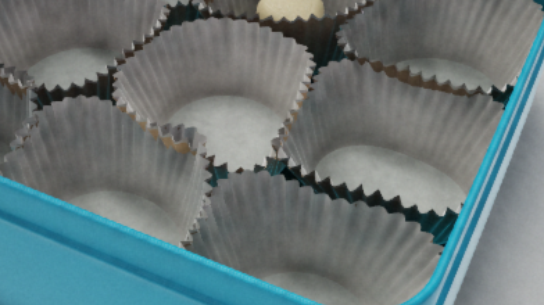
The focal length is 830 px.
Along the camera's viewing axis, the paper cup at (458,24) is 32 cm out.
Along the camera's viewing axis, point (337,187) is 23 cm out.
Along the camera's viewing axis, point (235,190) is 24 cm out.
Along the camera's viewing axis, point (261,45) is 29 cm out.
Along the camera's viewing axis, point (232,96) is 30 cm out.
Along the camera's viewing axis, point (203,271) is 18 cm out.
